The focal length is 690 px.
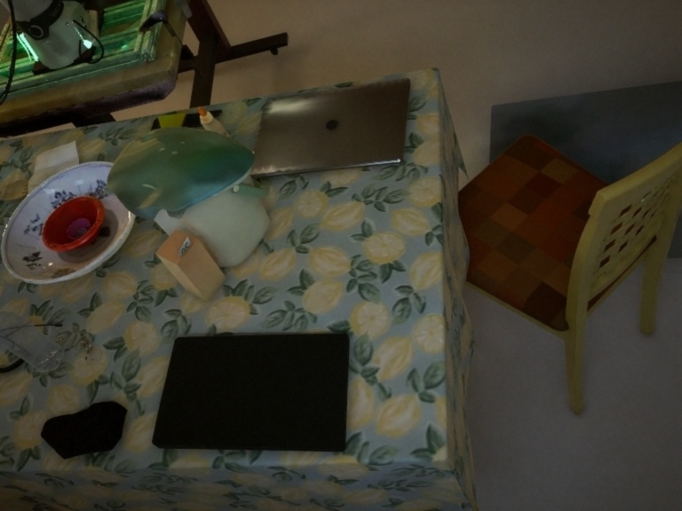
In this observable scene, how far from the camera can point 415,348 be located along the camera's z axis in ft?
3.875

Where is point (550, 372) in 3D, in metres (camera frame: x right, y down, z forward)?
(0.566, 0.316, 1.865)

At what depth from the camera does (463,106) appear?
2.520m

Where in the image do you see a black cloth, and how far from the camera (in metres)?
(107, 432), 1.218 metres

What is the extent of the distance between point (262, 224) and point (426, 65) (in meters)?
1.562

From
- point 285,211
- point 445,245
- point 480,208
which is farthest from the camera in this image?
point 480,208

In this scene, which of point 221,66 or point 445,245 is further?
point 221,66

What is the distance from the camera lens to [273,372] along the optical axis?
120.8cm

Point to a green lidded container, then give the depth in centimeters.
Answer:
[182, 171], 123.4 centimeters

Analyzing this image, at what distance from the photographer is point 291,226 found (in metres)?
1.412

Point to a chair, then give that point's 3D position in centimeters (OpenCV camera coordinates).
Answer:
[550,271], at (46.5, 3.5, 153.2)

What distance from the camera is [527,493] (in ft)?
5.591

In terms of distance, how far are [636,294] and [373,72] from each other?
4.524 feet

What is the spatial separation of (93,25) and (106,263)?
73.7 cm

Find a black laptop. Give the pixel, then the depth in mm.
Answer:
(210, 404), 1200 mm

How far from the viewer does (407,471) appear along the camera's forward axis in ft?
3.660

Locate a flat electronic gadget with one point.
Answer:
(279, 150)

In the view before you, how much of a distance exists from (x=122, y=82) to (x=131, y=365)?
2.601ft

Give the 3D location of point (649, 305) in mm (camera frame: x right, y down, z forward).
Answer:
(786, 128, 1753)

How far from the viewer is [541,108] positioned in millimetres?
2407

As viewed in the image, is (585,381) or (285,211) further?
(585,381)

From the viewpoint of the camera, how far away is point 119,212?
155.7 cm
